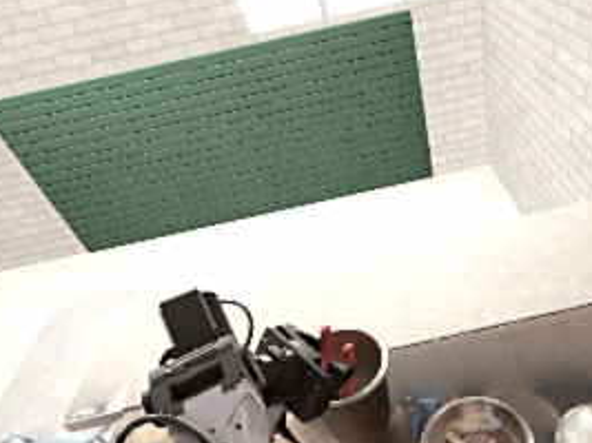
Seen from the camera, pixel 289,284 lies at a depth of 1071 millimetres.
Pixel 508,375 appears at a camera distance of 682 millimetres.
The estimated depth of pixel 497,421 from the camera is 555 millimetres.
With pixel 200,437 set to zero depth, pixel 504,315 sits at 468 millimetres.
